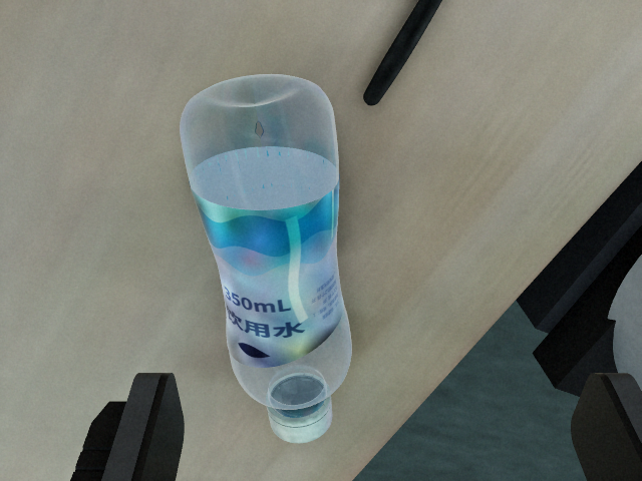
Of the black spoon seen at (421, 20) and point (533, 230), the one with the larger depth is point (533, 230).
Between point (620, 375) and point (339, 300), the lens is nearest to point (620, 375).
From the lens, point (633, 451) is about 0.11 m away.
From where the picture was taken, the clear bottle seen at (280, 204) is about 0.20 m away.
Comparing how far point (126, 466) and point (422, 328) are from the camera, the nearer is point (126, 466).
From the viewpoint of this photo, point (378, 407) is 0.34 m away.
